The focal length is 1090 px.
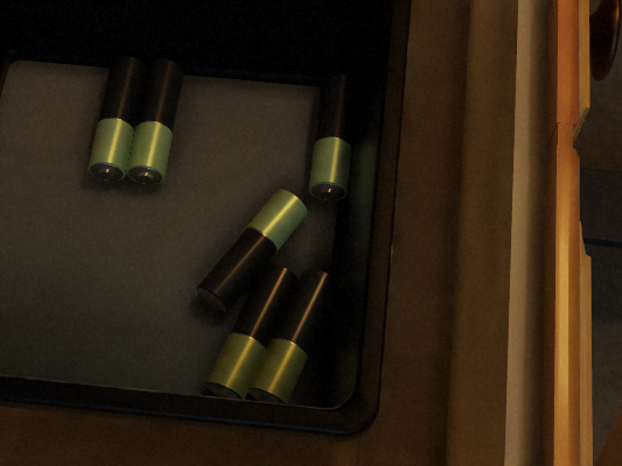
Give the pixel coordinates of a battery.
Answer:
[100, 163]

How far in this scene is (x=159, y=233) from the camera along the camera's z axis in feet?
1.304

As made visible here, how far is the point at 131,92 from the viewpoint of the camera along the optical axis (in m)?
0.410

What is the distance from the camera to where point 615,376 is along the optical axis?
1007 millimetres

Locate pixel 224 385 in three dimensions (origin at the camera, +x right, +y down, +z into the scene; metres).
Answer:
(-0.028, 0.050, 0.357)

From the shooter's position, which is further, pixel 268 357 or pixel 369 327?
pixel 268 357

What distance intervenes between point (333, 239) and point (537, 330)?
0.146m

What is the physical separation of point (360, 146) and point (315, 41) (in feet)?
0.154

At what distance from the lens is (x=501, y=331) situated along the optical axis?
27.3 cm

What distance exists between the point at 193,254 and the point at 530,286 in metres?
0.160

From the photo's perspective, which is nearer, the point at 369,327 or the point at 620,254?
the point at 369,327

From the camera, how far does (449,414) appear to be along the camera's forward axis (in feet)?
1.202

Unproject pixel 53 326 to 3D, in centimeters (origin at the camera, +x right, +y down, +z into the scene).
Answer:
(-9.0, 3.3, 38.0)

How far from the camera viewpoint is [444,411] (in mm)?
373

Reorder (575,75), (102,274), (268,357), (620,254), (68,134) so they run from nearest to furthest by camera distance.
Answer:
(575,75)
(268,357)
(102,274)
(68,134)
(620,254)

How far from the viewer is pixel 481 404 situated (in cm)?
29.4

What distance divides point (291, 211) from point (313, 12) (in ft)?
0.249

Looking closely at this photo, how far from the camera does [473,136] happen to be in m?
0.387
